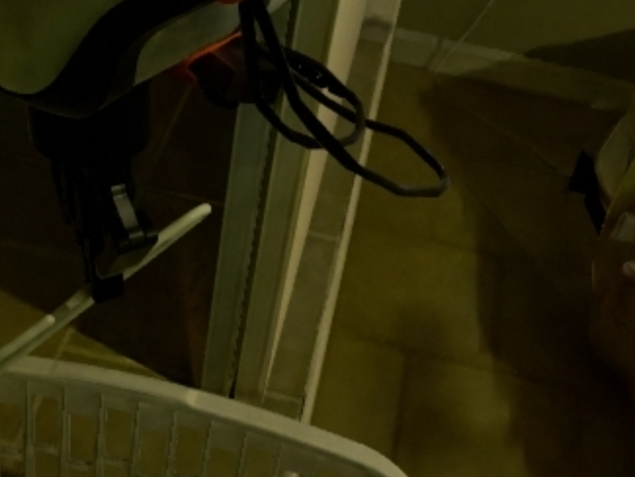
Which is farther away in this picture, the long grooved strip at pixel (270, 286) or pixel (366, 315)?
pixel (366, 315)
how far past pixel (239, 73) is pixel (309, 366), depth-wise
0.73 m
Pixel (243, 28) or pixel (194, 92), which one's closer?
pixel (243, 28)
